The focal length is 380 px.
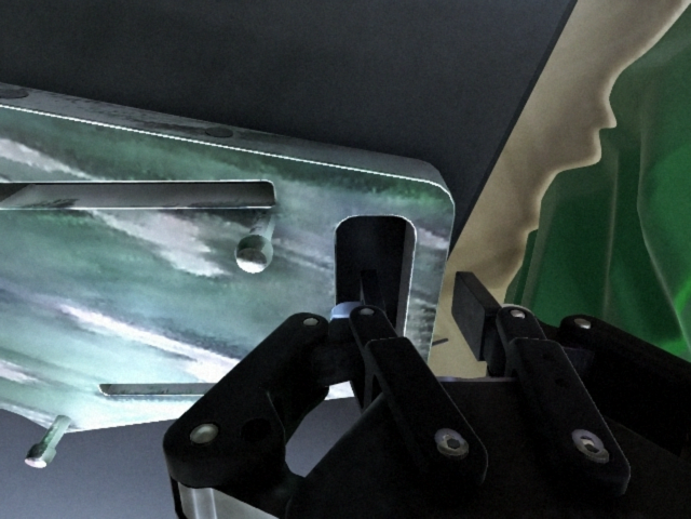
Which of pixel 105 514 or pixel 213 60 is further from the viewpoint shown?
pixel 105 514

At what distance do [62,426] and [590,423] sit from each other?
24.3 cm

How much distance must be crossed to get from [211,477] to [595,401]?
0.371 feet

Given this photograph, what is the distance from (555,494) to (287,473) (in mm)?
50

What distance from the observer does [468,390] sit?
0.301ft

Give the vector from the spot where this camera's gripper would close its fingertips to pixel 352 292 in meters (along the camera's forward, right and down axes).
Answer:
(0.016, -0.027, 0.002)

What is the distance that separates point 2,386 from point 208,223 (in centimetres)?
15.5

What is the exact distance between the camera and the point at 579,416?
0.248ft

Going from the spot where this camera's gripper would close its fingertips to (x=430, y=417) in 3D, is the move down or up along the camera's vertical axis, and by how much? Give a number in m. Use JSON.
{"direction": "down", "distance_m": 0.017}

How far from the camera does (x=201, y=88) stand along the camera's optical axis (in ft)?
0.440

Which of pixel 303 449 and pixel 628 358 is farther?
pixel 303 449

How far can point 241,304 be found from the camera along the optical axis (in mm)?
161

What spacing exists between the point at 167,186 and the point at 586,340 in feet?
0.508

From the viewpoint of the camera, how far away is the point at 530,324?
11.7cm

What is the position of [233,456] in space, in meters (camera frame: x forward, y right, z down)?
(0.071, -0.021, 0.037)

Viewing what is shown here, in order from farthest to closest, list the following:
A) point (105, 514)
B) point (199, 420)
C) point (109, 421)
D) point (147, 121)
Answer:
1. point (105, 514)
2. point (109, 421)
3. point (147, 121)
4. point (199, 420)

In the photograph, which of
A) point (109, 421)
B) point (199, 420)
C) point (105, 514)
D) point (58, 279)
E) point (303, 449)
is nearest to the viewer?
point (199, 420)

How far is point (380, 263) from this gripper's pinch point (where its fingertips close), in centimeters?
2.0

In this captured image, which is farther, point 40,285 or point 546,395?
point 40,285

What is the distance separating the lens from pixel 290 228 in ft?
0.460

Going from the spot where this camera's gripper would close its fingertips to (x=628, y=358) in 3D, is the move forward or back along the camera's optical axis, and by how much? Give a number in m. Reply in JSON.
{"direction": "back", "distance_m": 0.067}

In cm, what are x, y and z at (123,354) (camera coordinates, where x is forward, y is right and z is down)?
(17.8, -10.4, 4.4)

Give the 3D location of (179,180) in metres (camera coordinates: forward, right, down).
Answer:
(0.129, -0.056, -0.027)

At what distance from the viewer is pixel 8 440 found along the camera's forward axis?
0.846 ft

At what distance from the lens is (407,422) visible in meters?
0.075

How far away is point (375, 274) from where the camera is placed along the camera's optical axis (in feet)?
0.520

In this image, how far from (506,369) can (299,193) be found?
0.085 meters
